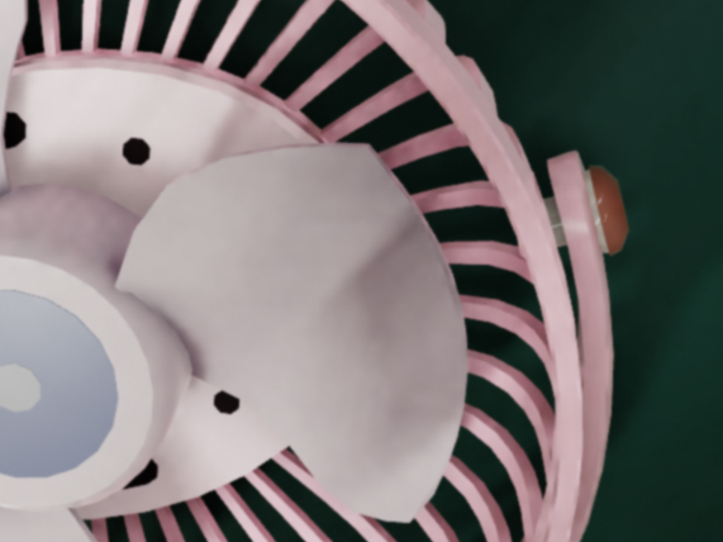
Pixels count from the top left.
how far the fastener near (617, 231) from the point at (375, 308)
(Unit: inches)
around 1.3 inches

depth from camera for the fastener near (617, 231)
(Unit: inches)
around 8.2 inches

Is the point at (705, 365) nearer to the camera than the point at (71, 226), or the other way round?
the point at (71, 226)

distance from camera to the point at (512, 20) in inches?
around 9.7 inches

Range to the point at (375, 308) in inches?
around 8.4 inches

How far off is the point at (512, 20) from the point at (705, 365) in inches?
around 2.7 inches

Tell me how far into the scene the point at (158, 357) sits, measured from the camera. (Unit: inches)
around 8.4 inches

